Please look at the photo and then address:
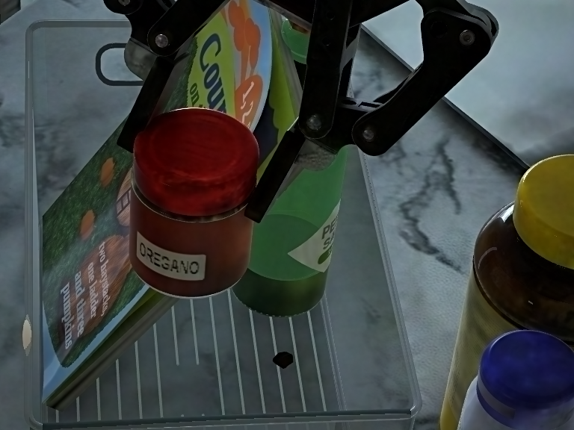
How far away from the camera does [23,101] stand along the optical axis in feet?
3.144

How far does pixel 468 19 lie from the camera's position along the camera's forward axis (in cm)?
55.6

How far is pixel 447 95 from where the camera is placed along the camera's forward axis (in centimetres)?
97.6

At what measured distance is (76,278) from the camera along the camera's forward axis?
81.4 centimetres

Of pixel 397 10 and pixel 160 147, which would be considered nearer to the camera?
pixel 160 147

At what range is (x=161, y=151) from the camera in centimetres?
58.8

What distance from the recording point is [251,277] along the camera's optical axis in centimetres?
82.5

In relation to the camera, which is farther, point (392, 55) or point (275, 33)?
point (392, 55)

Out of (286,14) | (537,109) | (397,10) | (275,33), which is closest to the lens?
(286,14)

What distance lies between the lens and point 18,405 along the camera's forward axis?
794 mm

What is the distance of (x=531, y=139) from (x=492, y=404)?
32.9cm

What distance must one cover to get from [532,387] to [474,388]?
3.5 centimetres

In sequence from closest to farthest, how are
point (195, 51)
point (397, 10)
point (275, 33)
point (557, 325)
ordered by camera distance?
point (557, 325) < point (275, 33) < point (195, 51) < point (397, 10)

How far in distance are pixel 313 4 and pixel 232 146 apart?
0.061 m

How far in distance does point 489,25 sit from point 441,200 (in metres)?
0.362

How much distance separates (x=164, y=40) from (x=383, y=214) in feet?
1.150

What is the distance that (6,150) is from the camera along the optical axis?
92.6 centimetres

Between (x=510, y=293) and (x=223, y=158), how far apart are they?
0.529 ft

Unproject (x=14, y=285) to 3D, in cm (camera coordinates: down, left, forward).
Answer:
(3.5, 13.7, 85.1)

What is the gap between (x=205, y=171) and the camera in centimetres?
58.3

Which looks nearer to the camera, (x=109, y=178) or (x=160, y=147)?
(x=160, y=147)

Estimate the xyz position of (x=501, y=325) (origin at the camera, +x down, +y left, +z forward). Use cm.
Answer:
(4.6, -8.9, 70.1)

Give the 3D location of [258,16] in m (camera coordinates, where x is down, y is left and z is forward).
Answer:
(-0.089, 0.013, 0.764)
